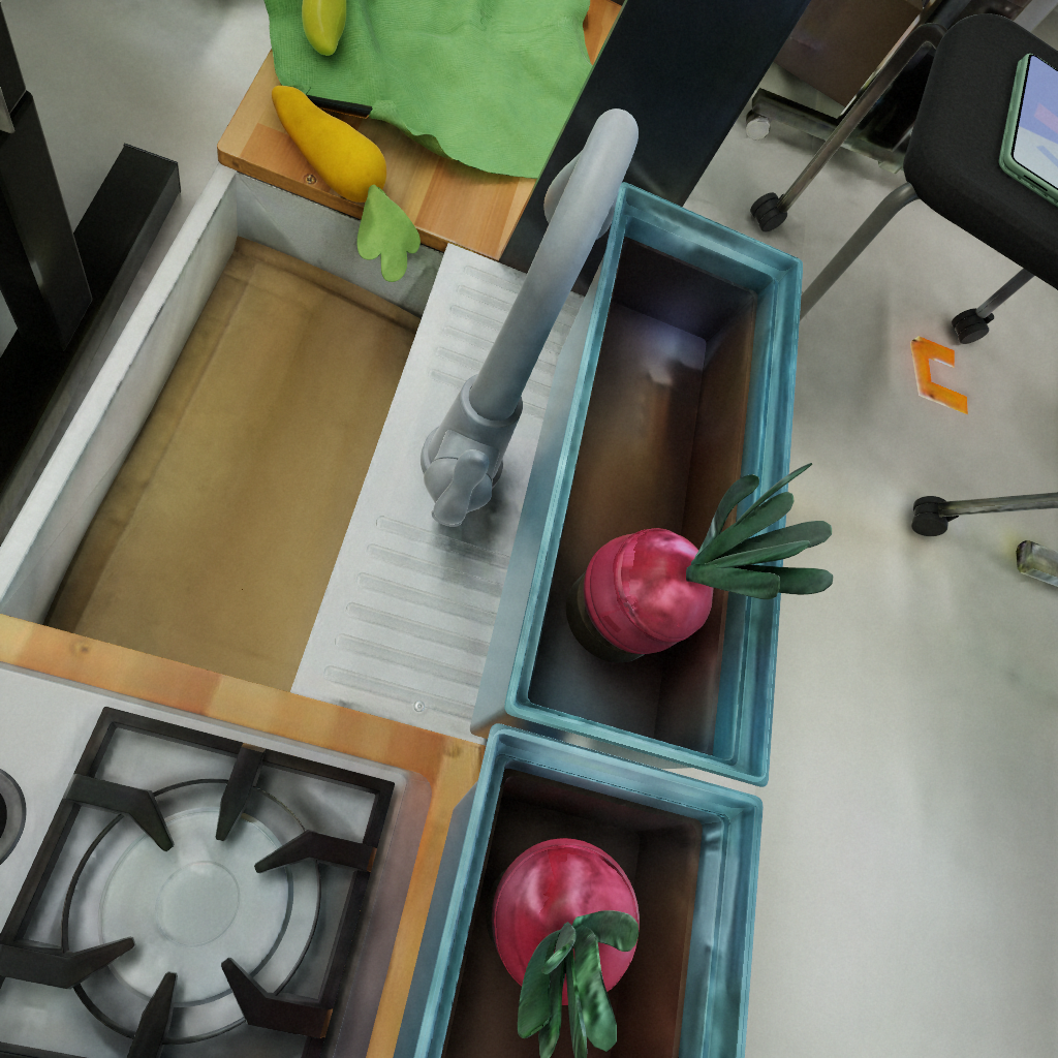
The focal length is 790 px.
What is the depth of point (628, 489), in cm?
38.8
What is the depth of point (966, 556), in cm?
138.8
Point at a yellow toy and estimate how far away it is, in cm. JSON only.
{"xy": [319, 14], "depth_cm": 55.4}
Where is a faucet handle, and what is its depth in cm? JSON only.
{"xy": [453, 503], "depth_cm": 40.5}
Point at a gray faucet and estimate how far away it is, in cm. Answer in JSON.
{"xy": [587, 212], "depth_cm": 30.9}
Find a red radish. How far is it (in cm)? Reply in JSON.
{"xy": [582, 918], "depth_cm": 23.9}
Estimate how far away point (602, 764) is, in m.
0.269
